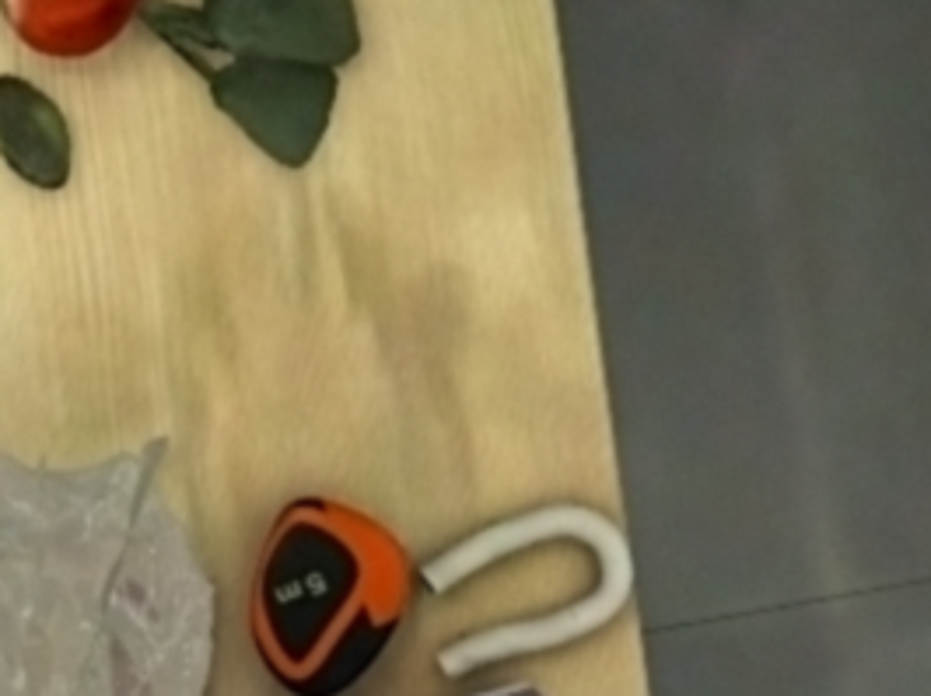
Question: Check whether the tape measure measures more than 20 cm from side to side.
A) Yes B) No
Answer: B

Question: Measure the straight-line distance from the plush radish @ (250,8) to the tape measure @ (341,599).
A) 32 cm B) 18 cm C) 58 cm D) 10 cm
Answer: A

